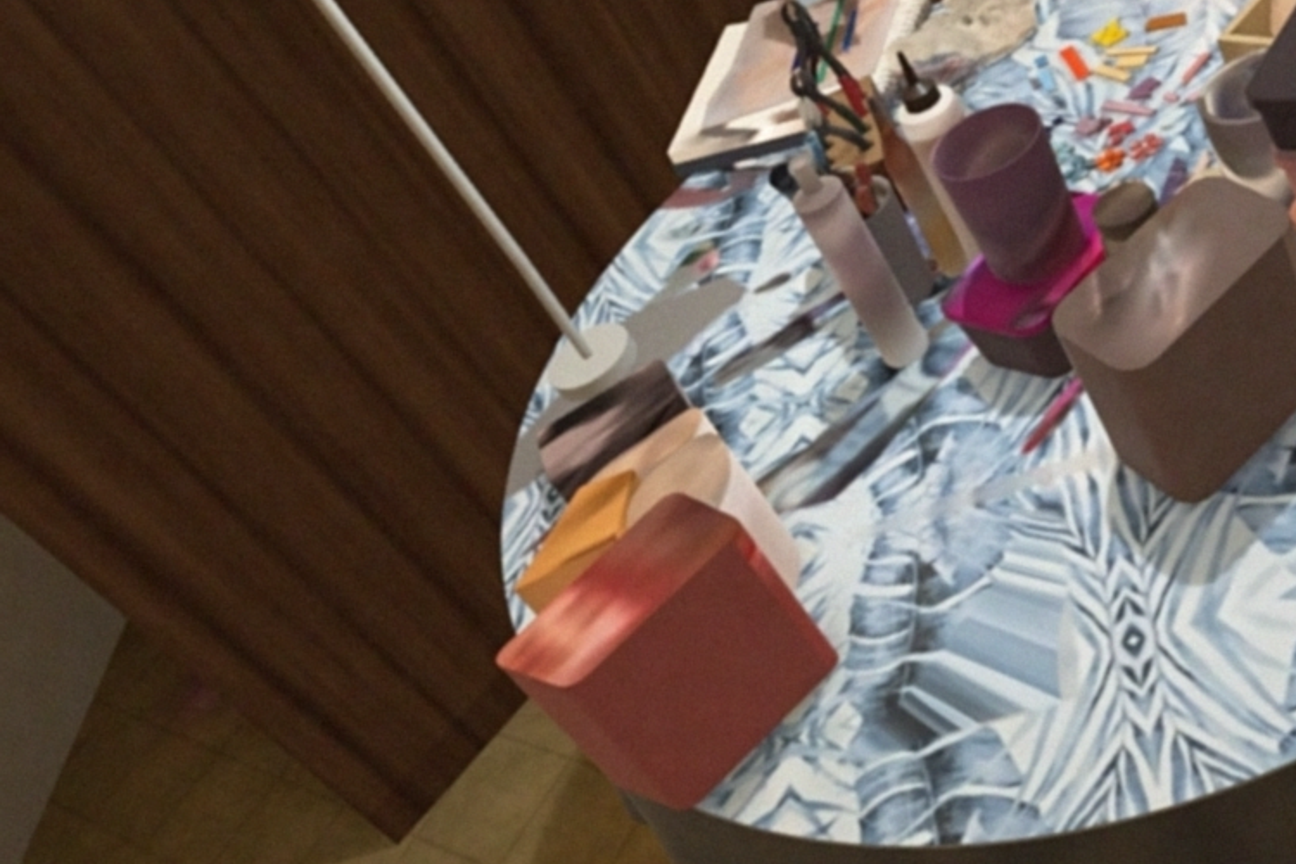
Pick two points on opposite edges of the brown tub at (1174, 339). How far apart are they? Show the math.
Actual span ≈ 18.9 cm
Edge pixels: (1121, 245), (1285, 423)
Span in pixels = √((1285 - 1121)² + (423 - 245)²) = 242 px
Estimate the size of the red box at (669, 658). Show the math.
Actual span ≈ 21.0 cm
Edge pixels: (578, 747), (769, 561)
Span in pixels = √((769 - 578)² + (747 - 561)²) = 267 px
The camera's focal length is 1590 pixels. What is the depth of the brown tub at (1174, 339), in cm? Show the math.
Depth = focal length × actual span / span in pixels = 1590 × 18.9 / 242 = 124.2 cm
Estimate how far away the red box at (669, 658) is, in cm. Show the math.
Depth = focal length × actual span / span in pixels = 1590 × 21.0 / 267 = 125.1 cm
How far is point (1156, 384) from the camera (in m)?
1.148
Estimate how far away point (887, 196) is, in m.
1.498
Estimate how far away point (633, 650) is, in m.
1.148
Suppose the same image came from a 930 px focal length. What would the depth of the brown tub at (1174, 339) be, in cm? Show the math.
Depth = focal length × actual span / span in pixels = 930 × 18.9 / 242 = 72.6 cm
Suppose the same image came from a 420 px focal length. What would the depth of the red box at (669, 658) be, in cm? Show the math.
Depth = focal length × actual span / span in pixels = 420 × 21.0 / 267 = 33.0 cm
